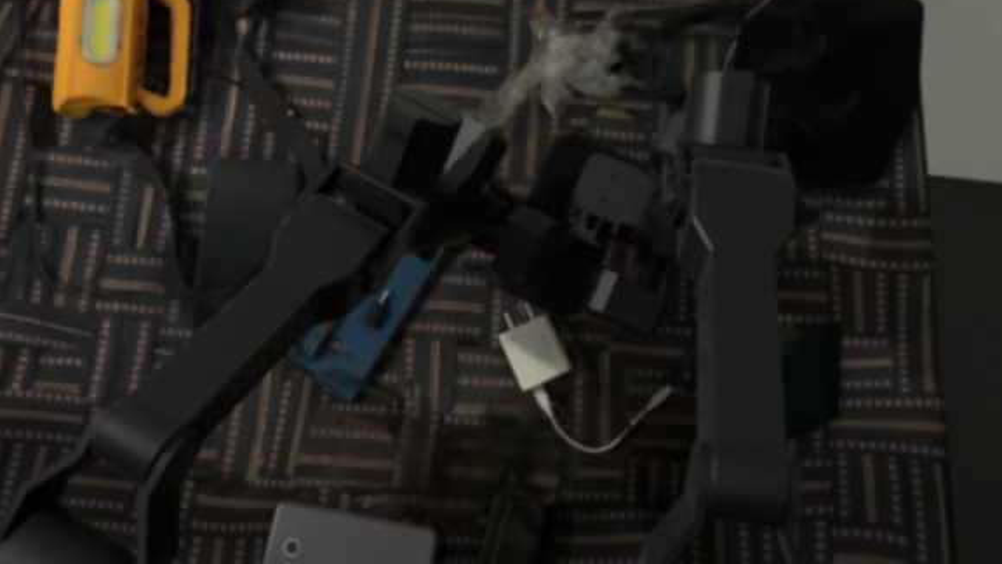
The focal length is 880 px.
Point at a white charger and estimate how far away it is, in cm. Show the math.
Position in the image: (536, 352)
Edge pixels: (506, 356), (554, 333)
Span in pixels = √((554 − 506)² + (356 − 333)²) = 53 px
Actual span ≈ 4.8 cm
Depth = focal length × actual span ÷ span in pixels = 880 × 4.8 ÷ 53 = 79.7 cm
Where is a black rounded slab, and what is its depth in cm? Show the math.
Position in the image: (244, 225)
Edge pixels: (240, 283), (255, 160)
Span in pixels = √((255 − 240)² + (283 − 160)²) = 124 px
Actual span ≈ 11.8 cm
Depth = focal length × actual span ÷ span in pixels = 880 × 11.8 ÷ 124 = 83.7 cm
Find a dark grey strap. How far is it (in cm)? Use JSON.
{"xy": [100, 127], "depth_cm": 82.1}
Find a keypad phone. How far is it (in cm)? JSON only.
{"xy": [545, 552], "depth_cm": 74.8}
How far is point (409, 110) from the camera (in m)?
0.611
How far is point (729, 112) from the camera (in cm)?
59.8
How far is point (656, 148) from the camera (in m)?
0.728
